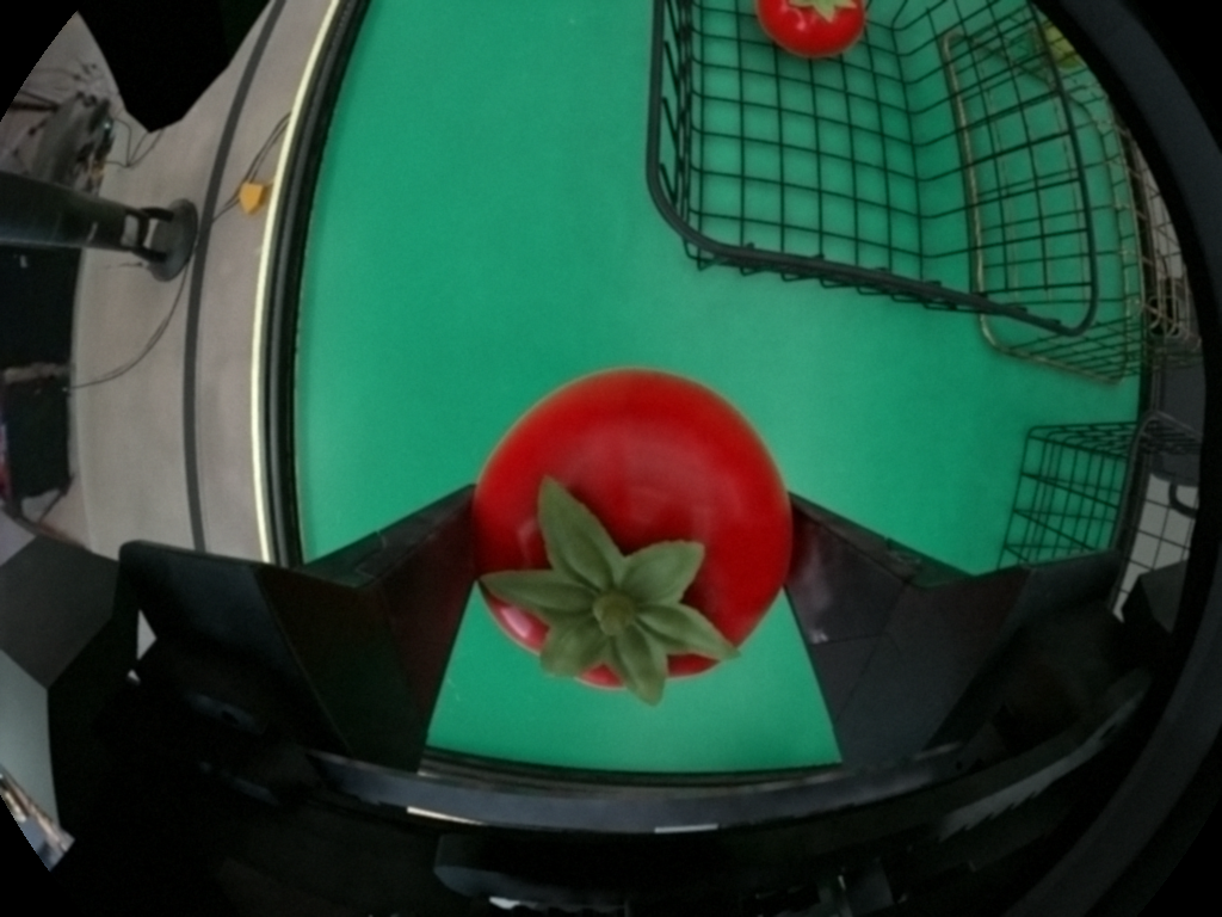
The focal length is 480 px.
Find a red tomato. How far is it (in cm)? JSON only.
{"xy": [643, 478], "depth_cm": 7.5}
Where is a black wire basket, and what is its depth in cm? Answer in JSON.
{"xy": [872, 281], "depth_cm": 14.1}
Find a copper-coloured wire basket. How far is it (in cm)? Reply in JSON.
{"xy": [1037, 359], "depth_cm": 25.3}
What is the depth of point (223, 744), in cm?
3.5
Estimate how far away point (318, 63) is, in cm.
21.9
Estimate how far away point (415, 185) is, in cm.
25.2
